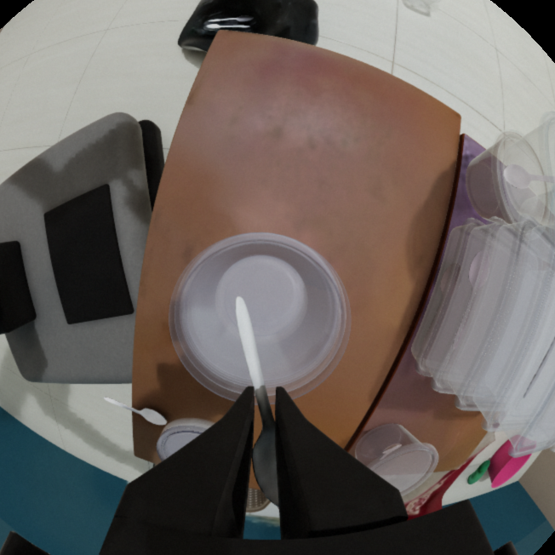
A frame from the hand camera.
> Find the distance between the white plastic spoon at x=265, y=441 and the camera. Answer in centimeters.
Estimated at 9.7 cm.
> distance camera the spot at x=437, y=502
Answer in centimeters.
74.3 cm.
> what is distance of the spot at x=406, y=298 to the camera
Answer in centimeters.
Maybe 26.1 cm.
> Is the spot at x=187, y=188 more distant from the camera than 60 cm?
Nope
